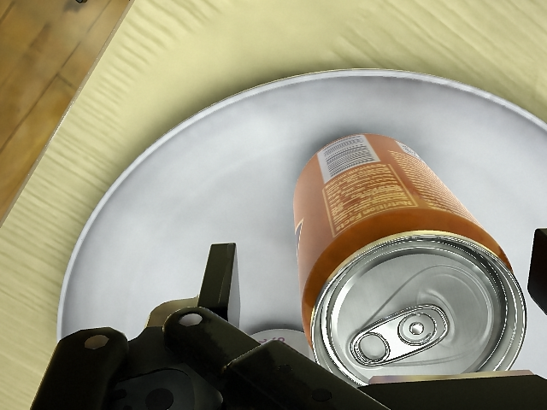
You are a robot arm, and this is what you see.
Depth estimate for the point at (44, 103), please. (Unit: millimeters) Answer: The point at (44, 103) sits about 947mm away.
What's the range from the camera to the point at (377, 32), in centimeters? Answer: Its depth is about 22.0cm.
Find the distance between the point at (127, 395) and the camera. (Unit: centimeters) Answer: The camera is 10.9cm from the point at (127, 395).
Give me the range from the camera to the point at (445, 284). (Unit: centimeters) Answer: Estimated at 13.8cm.
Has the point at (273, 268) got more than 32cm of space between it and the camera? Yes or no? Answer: No
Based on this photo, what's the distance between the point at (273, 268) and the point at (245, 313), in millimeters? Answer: I'd say 26mm.
